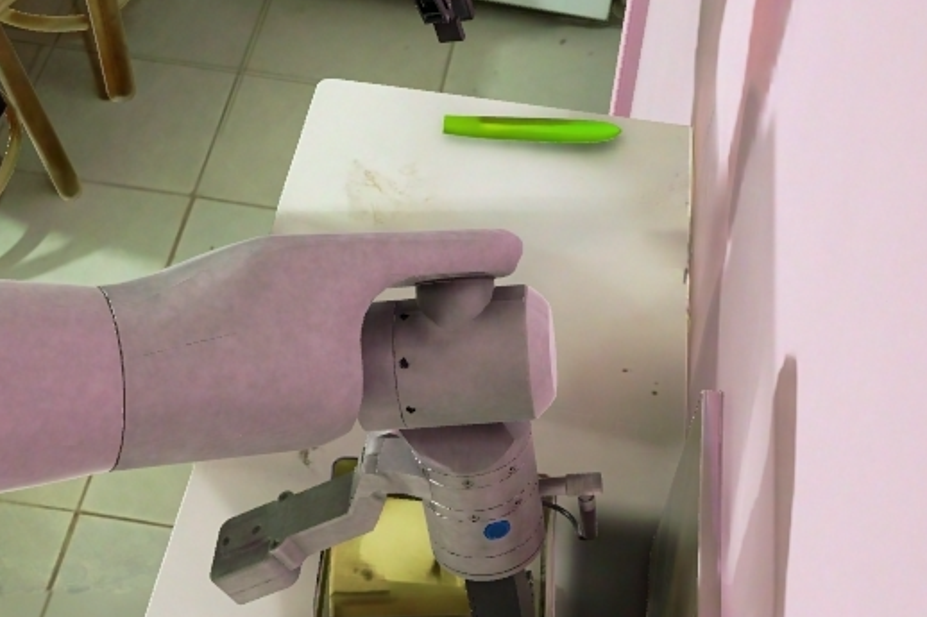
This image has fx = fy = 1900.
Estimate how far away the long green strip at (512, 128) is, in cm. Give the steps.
Physical span ≈ 13.7 cm
Edge pixels: (443, 126), (620, 133)
Span in the image = √((620 - 443)² + (133 - 126)²) = 177 px
Distance = focal length · physical span / span in the image = 1900 · 13.7 / 177 = 147.1 cm
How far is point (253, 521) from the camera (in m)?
0.96
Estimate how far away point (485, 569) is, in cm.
91.3
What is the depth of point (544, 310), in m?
0.83
